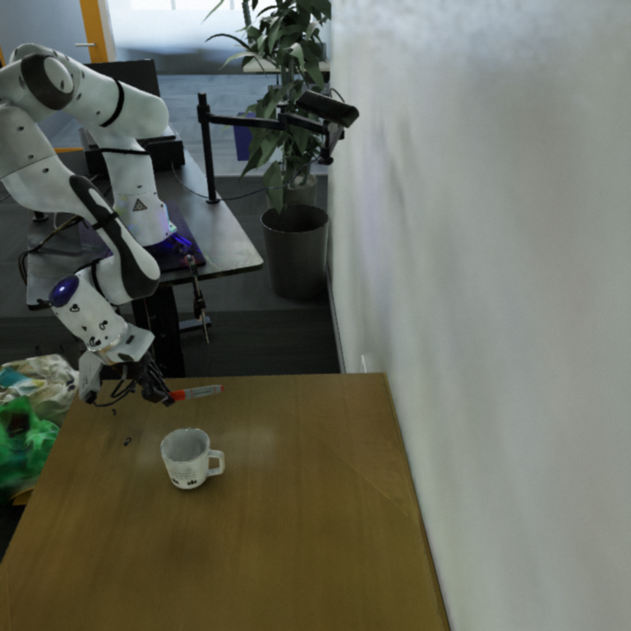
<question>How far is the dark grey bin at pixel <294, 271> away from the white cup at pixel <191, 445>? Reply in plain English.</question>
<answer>The distance of the dark grey bin at pixel <294, 271> from the white cup at pixel <191, 445> is about 193 cm.</answer>
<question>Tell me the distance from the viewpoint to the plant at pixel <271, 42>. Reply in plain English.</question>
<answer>The depth of the plant at pixel <271, 42> is 266 cm.</answer>
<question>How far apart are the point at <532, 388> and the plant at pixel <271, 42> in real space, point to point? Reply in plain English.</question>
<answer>The distance from the point at <532, 388> to the plant at pixel <271, 42> is 248 cm.</answer>
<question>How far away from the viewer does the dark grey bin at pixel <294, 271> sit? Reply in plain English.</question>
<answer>The dark grey bin at pixel <294, 271> appears at a camera distance of 306 cm.</answer>
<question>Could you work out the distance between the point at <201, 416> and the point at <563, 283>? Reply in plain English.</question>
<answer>A straight line from the point at <201, 416> to the point at <563, 283> would be 97 cm long.</answer>
